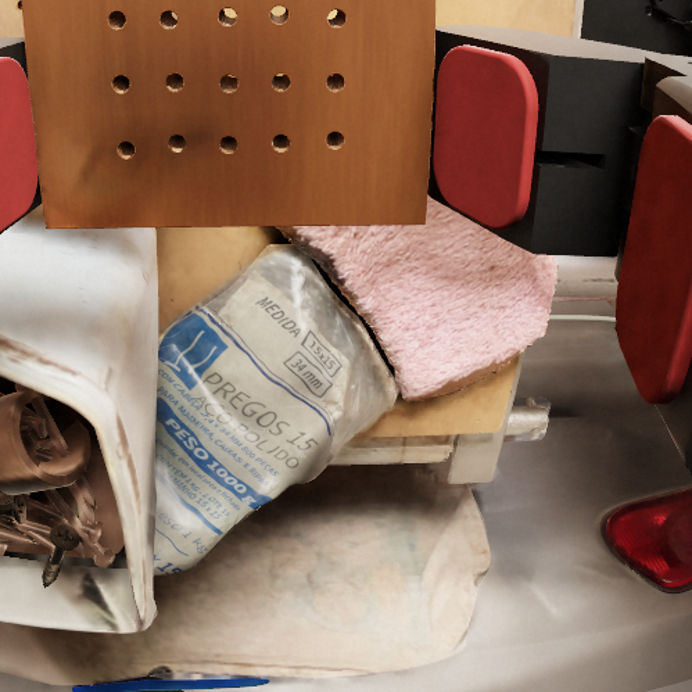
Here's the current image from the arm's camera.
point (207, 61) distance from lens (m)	0.136
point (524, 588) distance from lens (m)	0.532
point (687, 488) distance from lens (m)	0.626
